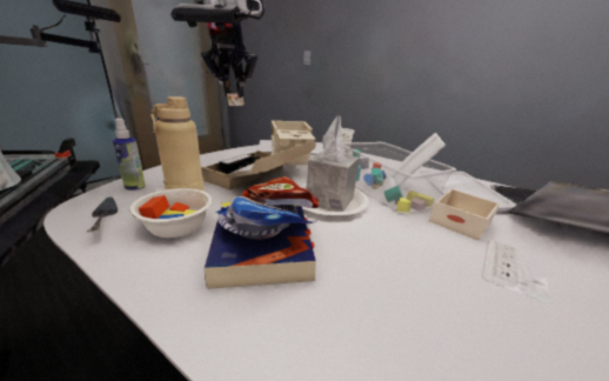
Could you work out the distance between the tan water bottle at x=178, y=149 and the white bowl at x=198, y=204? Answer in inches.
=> Somewhere around 5.5 inches.
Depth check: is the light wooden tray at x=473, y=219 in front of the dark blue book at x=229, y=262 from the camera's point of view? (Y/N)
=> N
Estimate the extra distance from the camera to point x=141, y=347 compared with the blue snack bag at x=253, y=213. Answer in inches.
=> The gap is 30.6 inches.
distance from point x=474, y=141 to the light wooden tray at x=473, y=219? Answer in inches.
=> Roughly 64.6 inches in a straight line.
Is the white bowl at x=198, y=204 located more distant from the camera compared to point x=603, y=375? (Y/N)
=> Y
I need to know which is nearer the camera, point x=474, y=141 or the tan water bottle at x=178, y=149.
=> That would be the tan water bottle at x=178, y=149.
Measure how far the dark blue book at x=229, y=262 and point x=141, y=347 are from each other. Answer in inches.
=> It comes to 42.2 inches.
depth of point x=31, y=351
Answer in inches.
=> Close to 47.2 inches.
